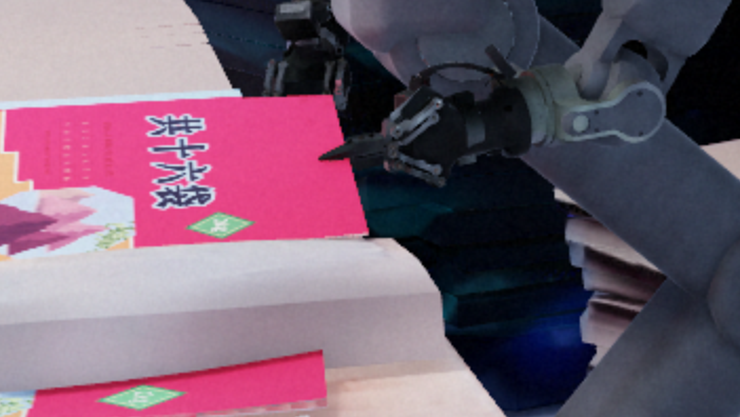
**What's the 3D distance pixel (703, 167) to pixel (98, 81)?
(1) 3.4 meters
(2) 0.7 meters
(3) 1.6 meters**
(2) 0.7 meters

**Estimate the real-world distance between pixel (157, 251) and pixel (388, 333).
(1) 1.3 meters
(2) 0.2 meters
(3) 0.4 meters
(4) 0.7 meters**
(2) 0.2 meters

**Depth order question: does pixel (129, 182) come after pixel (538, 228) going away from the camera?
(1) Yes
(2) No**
(2) No

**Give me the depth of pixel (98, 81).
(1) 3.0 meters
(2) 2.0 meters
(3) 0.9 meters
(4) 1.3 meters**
(1) 3.0 meters

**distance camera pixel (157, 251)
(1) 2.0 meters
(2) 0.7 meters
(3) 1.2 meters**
(1) 2.0 meters

